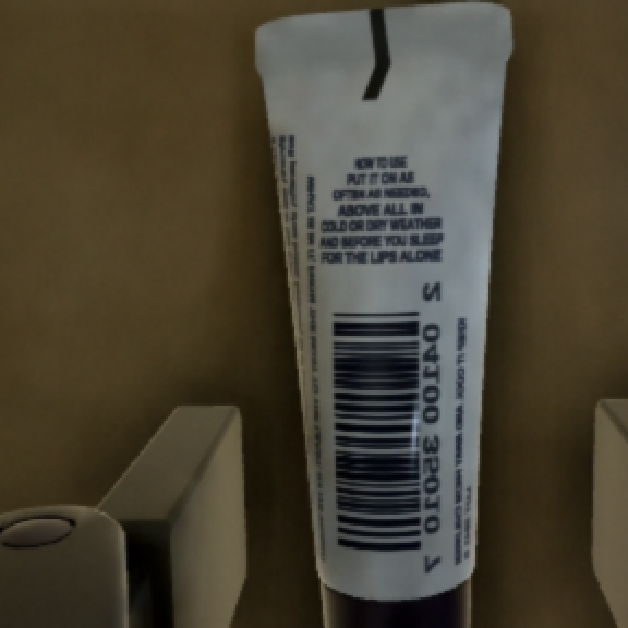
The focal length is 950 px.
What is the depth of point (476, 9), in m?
0.10
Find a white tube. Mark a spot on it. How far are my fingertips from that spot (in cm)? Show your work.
Where the fingertips would meet: pixel (417, 483), depth ≈ 11.4 cm
White tube: pixel (367, 315), depth ≈ 9.9 cm
Ahead = object depth - fingertip depth = 9.9 - 11.4 = -1.5 cm
Right of the fingertips ≈ -0.6 cm
Down from the fingertips ≈ -2.0 cm
Straight-line distance = √(ahead² + right² + down²) = √((-1.5)² + (-0.6)² + (-2.0)²) = 2.6 cm
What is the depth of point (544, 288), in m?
0.11
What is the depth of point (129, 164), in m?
0.11
